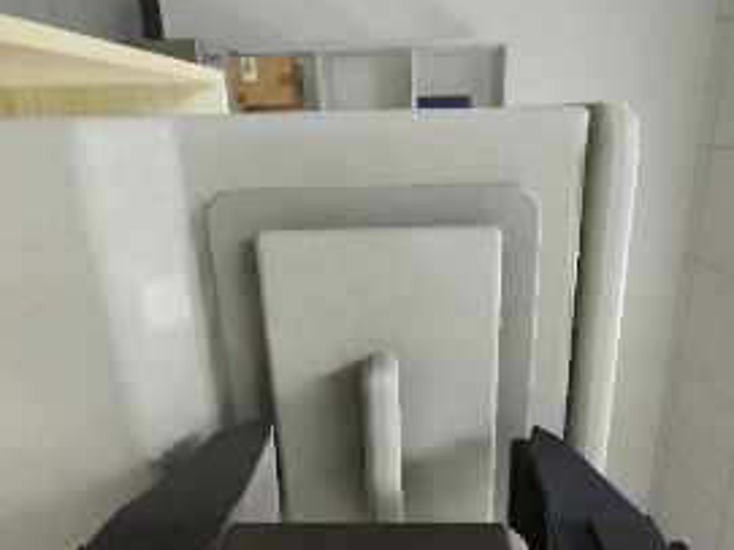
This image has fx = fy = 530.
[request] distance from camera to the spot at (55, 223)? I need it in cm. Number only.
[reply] 9.7
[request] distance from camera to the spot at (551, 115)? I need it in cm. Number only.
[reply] 10.2
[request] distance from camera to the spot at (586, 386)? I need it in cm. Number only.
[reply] 11.5
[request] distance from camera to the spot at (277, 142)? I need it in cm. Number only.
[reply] 10.7
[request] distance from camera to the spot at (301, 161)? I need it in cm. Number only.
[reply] 10.8
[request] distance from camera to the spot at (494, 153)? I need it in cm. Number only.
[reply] 10.4
